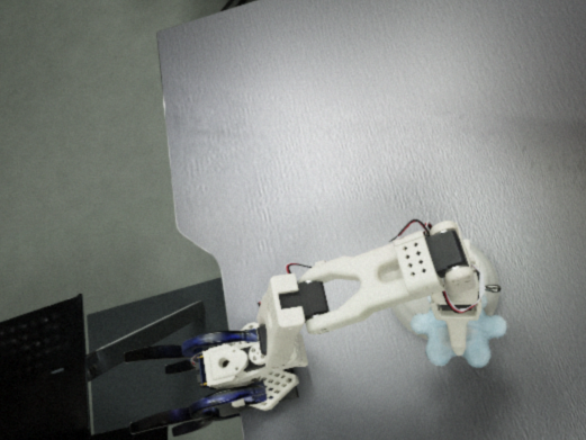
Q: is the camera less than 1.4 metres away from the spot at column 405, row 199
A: yes
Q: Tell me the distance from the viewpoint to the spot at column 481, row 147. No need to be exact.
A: 0.8 metres
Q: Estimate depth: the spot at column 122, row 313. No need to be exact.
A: 1.6 metres
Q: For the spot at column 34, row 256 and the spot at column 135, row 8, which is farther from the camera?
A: the spot at column 135, row 8
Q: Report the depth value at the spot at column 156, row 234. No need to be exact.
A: 1.7 metres
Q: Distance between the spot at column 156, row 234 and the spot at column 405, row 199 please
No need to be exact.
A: 1.1 metres
